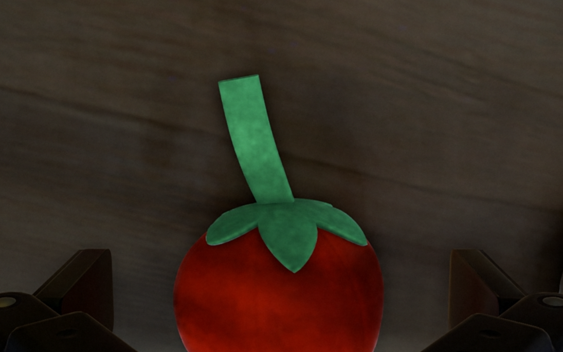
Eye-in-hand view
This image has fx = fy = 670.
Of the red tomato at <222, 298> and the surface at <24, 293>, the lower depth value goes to the surface at <24, 293>.
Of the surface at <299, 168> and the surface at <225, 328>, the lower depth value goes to the surface at <225, 328>.
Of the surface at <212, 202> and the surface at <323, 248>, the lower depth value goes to the surface at <323, 248>.
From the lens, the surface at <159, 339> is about 0.208 m away.
